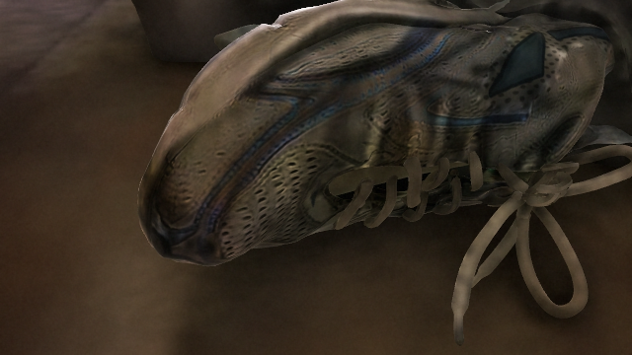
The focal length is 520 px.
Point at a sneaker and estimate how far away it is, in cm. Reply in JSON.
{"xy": [501, 124], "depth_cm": 22.3}
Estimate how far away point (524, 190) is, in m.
0.227
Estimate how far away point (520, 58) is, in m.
0.225
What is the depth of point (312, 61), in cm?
18.7
